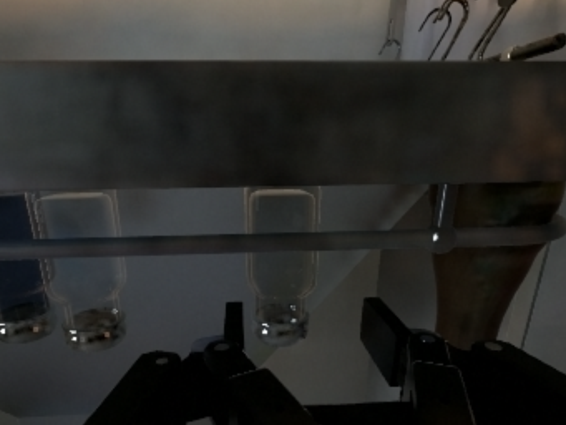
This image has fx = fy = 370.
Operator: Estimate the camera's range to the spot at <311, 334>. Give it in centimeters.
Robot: Close to 71.8 cm.
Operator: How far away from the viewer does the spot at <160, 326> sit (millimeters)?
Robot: Looks like 336 mm.
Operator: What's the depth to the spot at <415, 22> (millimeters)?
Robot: The spot at <415, 22> sits about 618 mm away.
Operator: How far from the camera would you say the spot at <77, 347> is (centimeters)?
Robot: 19.9 cm, roughly.
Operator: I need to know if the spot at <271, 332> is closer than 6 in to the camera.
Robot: no
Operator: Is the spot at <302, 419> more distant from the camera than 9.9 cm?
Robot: no
